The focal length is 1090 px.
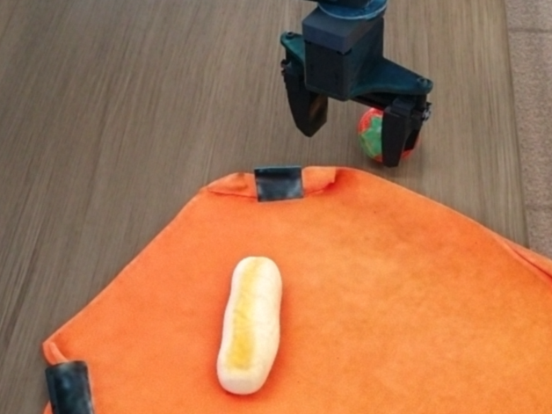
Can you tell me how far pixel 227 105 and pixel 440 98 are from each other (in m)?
0.16

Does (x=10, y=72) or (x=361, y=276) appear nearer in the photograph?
(x=361, y=276)

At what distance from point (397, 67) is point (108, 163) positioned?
23.6 centimetres

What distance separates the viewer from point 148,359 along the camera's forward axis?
64.3 centimetres

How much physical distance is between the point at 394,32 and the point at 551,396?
360 millimetres

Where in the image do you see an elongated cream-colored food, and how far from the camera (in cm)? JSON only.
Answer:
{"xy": [252, 293], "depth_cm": 64.9}

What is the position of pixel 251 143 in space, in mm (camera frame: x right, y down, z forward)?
(-17, -45, 782)

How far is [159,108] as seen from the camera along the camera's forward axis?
0.81 metres

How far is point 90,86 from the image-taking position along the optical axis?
83.2 centimetres

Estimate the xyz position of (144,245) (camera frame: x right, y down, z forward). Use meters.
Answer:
(-0.086, 0.025, 0.713)

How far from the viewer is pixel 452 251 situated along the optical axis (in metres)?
0.70

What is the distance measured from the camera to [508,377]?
2.064 ft

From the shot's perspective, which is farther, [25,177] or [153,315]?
[25,177]

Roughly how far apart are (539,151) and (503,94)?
111.9 cm

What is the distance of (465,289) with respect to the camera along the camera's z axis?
2.220 feet

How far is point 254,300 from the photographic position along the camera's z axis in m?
0.64

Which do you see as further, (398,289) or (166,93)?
(166,93)

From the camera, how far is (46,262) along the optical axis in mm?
704
